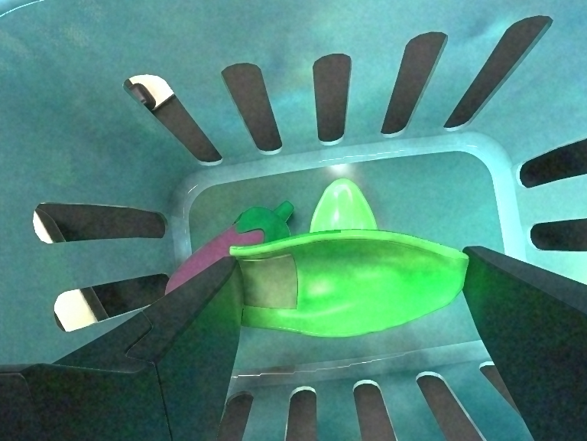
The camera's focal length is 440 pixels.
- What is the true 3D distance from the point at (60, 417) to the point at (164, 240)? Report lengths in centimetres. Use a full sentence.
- The distance from the point at (60, 417) to the point at (164, 240) is 18.3 cm.
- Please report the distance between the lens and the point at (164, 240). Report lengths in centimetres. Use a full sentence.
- The point at (164, 240) lies at roughly 21.9 cm from the camera.
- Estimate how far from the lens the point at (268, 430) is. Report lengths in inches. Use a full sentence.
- Relative to the camera, the point at (268, 430) sits at a depth of 7.4 in.
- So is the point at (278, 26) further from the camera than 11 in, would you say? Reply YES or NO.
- NO
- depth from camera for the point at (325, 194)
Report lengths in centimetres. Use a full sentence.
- From the lens, the point at (325, 194) is about 21.9 cm away.
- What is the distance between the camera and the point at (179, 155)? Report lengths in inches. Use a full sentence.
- In camera coordinates, the point at (179, 155) has a depth of 8.1 in.
